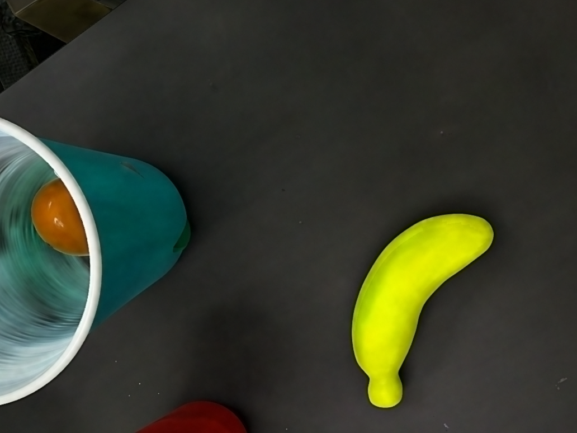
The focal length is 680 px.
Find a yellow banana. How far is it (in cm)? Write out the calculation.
Pixel: (427, 263)
Edges: (364, 371), (455, 213)
Span in pixels = sqrt((455 - 364)**2 + (371 - 213)**2) = 182 px
True span ~ 7.9 cm
Depth = focal length * true span / span in pixels = 680 * 7.9 / 182 = 29.5 cm
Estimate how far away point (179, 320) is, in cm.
33.1
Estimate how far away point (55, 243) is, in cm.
29.7
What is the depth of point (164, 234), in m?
0.288
